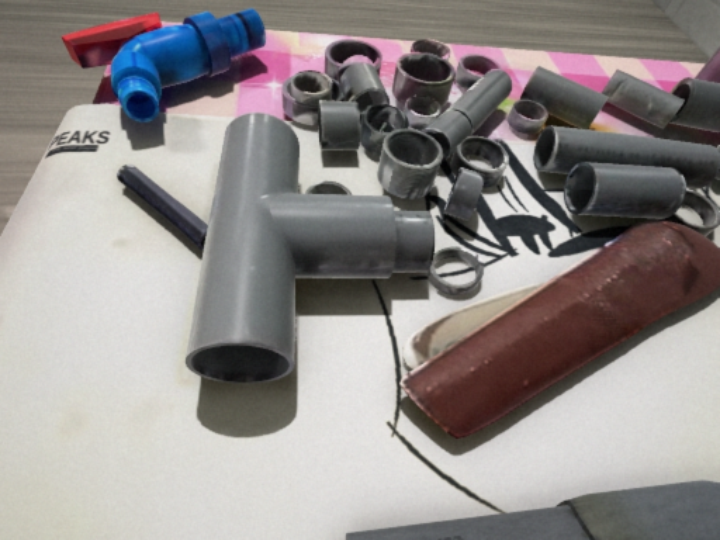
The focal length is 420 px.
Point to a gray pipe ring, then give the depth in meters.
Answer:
[436, 83], 0.246 meters

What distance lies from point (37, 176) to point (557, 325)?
0.787 feet

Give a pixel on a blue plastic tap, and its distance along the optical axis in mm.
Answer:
[148,56], 220 mm

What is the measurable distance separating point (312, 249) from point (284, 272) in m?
0.015

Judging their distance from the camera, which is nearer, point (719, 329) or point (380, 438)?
point (380, 438)

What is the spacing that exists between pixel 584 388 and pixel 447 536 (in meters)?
0.085

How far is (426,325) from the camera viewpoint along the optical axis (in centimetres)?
16.9

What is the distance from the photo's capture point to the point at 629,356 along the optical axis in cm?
17.5

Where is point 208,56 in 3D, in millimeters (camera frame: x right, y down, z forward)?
(-84, -119, 236)

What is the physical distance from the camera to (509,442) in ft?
0.492

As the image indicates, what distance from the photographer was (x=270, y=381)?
0.153 m

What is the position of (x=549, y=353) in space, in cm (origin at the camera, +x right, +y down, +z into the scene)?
(7.0, 3.1, 15.7)

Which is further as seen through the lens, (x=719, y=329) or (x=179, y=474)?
(x=719, y=329)

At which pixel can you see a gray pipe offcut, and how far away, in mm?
(660, 104), 263 mm

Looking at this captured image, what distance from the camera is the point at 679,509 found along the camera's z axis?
0.121m

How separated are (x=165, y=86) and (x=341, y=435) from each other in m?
0.209

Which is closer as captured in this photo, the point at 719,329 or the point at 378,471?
the point at 378,471

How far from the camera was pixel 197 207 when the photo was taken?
195 mm

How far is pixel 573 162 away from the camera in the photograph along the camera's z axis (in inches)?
8.74

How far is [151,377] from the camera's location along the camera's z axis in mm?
149
